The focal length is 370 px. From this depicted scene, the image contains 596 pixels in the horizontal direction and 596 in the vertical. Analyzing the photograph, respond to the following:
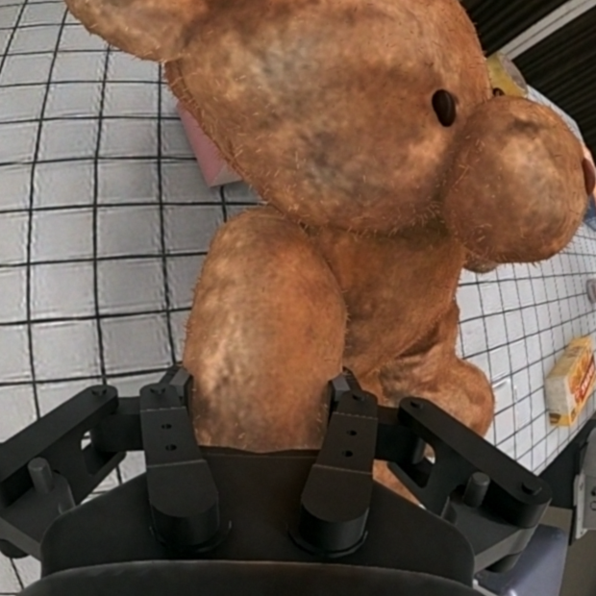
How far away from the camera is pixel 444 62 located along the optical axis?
0.315 ft

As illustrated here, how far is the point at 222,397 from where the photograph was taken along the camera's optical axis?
117 mm

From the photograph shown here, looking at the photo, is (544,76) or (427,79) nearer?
(427,79)

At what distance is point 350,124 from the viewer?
0.10 meters

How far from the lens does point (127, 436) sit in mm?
101

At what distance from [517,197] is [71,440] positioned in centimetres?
14.2

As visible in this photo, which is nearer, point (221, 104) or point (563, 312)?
point (221, 104)

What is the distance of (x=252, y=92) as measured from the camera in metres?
0.10

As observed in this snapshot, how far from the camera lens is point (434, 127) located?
4.06 inches

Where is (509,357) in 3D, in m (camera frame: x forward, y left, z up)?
(0.403, -0.262, -0.072)

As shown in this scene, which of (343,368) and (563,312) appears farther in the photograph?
(563,312)

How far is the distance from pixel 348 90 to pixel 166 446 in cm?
10.5

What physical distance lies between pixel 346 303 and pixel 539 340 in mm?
441

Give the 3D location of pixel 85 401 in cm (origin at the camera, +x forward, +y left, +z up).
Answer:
(9.4, 6.3, -3.1)

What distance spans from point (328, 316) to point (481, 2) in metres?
1.28

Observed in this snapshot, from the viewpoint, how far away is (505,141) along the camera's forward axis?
94mm

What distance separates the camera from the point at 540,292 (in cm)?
46.8
